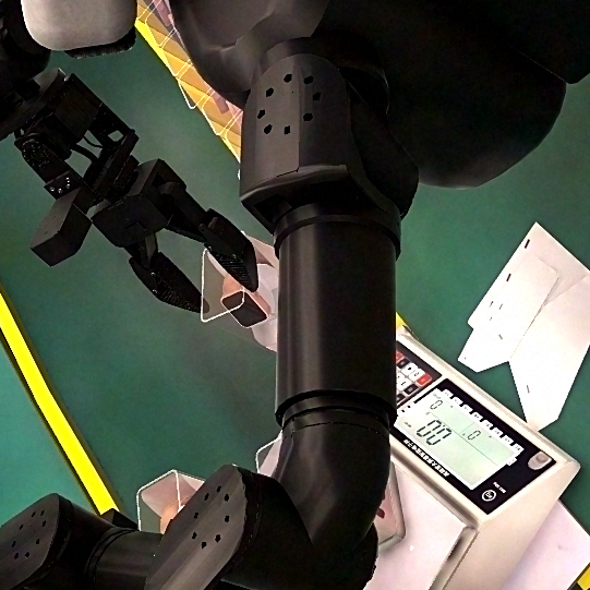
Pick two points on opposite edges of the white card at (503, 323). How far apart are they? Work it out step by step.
True size ≈ 13.4 cm
Edge pixels: (475, 371), (541, 260)
Size in the image = sqrt((541 - 475)^2 + (371 - 260)^2) = 129 px
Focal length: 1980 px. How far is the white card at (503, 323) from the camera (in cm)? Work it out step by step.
Depth = focal length * true size / size in the image = 1980 * 13.4 / 129 = 205.7 cm
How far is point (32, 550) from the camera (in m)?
1.523
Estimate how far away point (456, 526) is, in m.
1.881
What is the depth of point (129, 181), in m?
1.917
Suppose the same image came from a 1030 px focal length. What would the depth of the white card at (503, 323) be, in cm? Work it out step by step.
Depth = focal length * true size / size in the image = 1030 * 13.4 / 129 = 107.0 cm
